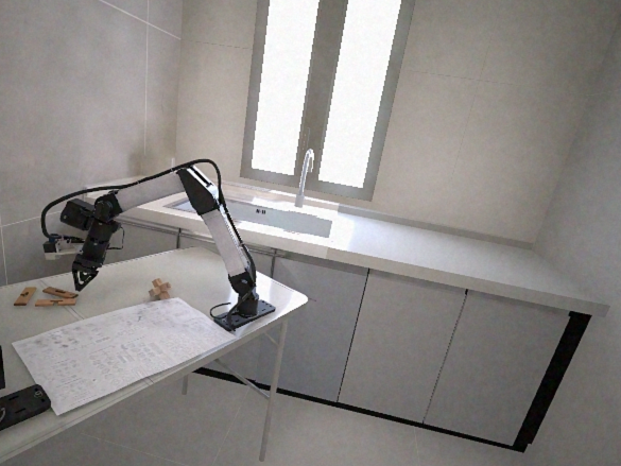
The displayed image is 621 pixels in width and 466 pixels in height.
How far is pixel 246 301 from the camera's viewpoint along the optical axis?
103.8 cm

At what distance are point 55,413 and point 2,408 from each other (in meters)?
0.085

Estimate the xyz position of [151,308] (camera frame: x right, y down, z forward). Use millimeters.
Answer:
(-467, 219, 1031)

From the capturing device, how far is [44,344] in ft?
2.643

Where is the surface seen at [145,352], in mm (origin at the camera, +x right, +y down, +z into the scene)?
(-397, 286, 845)

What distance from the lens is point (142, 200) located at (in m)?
0.937

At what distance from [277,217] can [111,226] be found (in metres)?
1.035

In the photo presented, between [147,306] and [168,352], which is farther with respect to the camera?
[147,306]

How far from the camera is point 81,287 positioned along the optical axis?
0.965 meters

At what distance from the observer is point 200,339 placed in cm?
93.6

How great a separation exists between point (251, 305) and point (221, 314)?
92mm

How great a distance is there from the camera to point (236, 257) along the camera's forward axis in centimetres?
100.4

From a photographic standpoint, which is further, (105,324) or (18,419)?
(105,324)

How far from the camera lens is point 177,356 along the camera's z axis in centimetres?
85.7

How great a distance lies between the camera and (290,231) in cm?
156.8

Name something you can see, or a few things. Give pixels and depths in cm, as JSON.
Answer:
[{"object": "white printed paper sheet", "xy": [151, 335], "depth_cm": 91.1}, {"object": "steel sink", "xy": [327, 230], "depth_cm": 191.3}]

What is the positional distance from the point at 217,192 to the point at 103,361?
1.602 feet
